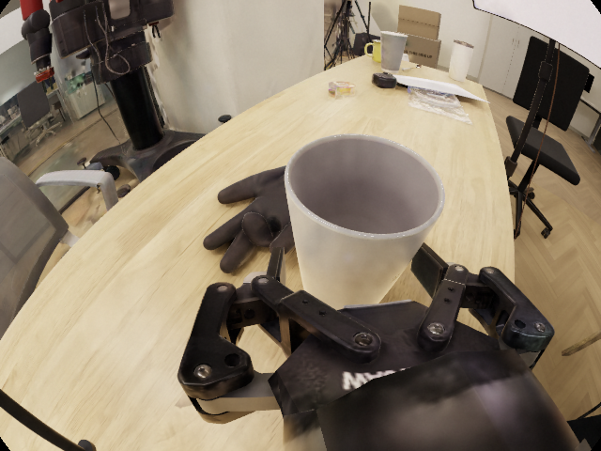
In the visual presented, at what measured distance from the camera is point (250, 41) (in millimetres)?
1129

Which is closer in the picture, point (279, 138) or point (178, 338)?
point (178, 338)

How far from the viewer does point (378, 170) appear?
0.533 feet

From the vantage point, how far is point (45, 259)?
46.0 cm

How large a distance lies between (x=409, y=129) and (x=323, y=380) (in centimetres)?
46.2

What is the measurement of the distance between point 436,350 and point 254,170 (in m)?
0.314

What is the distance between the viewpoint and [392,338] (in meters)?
0.077

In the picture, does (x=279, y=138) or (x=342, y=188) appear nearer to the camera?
(x=342, y=188)

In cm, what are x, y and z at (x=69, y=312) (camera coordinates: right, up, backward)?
(-26.7, -10.0, -19.4)

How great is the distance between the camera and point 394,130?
0.412 m

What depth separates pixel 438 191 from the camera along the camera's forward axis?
11.8cm

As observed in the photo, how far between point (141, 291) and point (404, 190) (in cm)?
25.6

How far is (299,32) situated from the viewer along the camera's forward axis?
141.0 cm

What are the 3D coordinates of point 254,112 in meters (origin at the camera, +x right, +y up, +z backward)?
(-0.094, 0.229, -0.472)

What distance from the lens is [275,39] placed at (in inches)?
50.23

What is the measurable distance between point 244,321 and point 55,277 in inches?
12.78

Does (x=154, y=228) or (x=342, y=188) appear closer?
(x=342, y=188)

